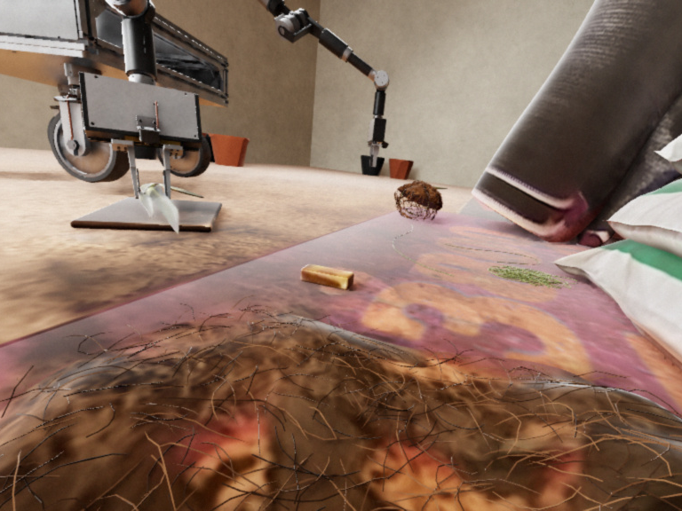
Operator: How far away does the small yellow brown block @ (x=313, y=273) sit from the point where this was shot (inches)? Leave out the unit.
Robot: 13.3
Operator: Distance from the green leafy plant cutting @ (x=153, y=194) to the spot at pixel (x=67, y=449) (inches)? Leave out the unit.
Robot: 19.2
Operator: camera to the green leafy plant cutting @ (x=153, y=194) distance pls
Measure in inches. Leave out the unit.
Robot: 21.3
